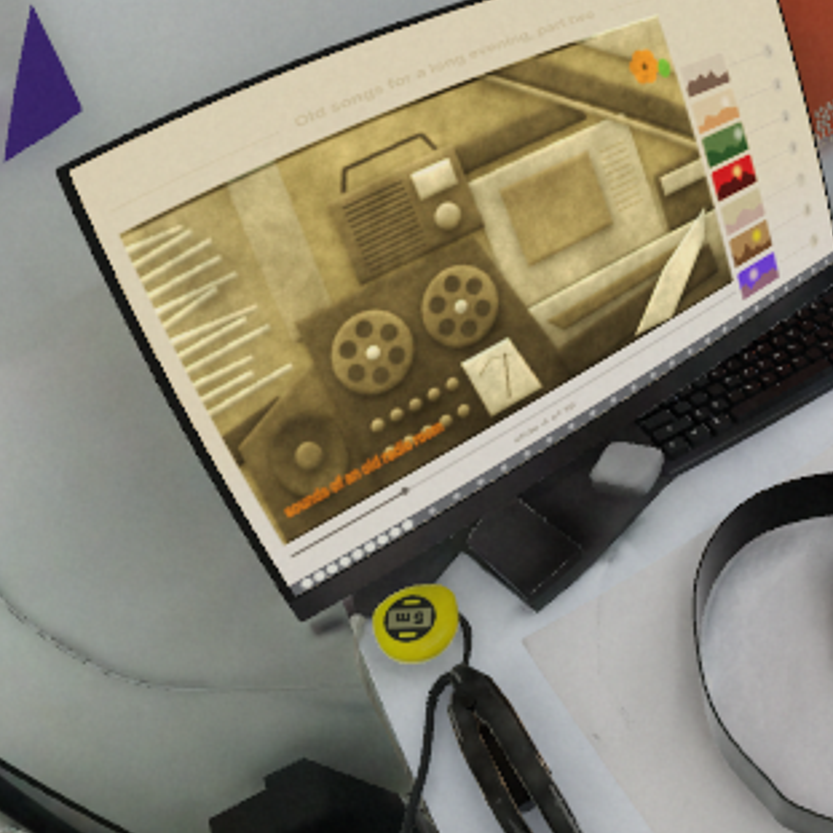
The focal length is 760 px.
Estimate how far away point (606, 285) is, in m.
0.513
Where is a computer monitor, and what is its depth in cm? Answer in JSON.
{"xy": [654, 204], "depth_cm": 51.8}
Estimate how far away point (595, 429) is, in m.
0.534
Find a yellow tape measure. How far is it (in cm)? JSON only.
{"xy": [429, 633], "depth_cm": 52.1}
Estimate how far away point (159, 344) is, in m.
0.390
